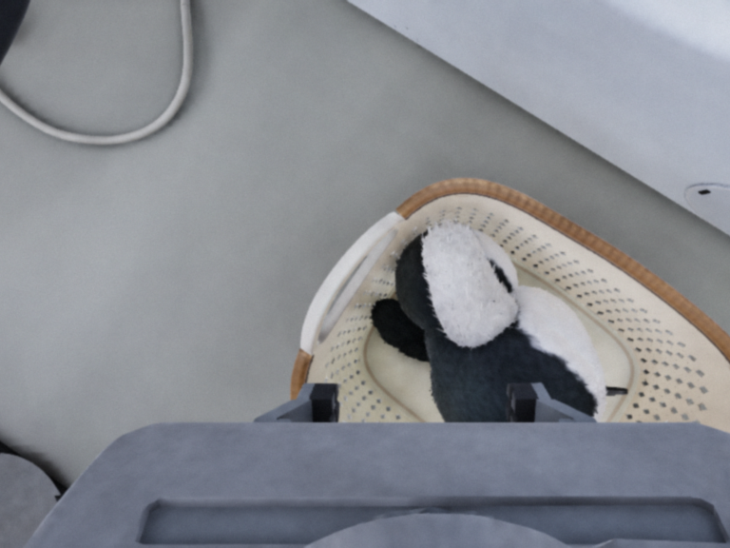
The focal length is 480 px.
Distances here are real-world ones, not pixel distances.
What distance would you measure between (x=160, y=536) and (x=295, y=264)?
1.257 feet

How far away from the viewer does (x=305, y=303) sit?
0.495m

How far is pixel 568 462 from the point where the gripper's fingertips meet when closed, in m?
0.085

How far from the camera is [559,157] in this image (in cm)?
45.5

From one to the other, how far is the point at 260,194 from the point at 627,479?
438 mm

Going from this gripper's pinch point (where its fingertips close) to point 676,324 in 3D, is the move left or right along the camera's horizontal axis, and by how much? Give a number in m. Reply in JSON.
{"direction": "right", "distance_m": 0.195}

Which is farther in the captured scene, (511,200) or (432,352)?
(432,352)

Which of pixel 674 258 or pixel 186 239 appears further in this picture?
pixel 186 239

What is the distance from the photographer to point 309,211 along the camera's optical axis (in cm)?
49.5

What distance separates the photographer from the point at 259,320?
503mm

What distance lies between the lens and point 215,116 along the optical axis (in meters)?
0.511

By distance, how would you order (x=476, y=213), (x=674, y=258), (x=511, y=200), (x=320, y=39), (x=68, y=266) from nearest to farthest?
(x=511, y=200), (x=476, y=213), (x=674, y=258), (x=320, y=39), (x=68, y=266)

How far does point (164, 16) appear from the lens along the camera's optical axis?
0.519 metres

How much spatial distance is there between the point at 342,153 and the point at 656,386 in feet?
1.254

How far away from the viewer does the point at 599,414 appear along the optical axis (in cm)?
34.4

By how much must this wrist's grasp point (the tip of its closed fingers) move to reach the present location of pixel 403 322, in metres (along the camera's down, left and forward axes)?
(-0.009, -0.010, 0.230)

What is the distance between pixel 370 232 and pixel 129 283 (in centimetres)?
32.1

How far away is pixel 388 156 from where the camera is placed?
1.581 ft

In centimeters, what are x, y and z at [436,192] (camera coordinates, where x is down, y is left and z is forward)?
(-5.5, -4.9, 32.1)

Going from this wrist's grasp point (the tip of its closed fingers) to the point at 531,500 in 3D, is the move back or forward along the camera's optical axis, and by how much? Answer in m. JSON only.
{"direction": "back", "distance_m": 0.091}

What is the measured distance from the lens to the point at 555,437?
146 millimetres

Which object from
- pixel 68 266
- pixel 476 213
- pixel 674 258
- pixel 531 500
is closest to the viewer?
pixel 531 500

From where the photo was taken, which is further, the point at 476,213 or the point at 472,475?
the point at 476,213

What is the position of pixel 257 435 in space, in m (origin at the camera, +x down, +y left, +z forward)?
(0.051, 0.034, 0.157)

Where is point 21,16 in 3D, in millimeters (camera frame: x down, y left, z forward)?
(-122, 162, 247)

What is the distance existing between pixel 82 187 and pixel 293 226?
22.7 cm

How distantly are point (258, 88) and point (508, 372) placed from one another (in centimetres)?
37.3
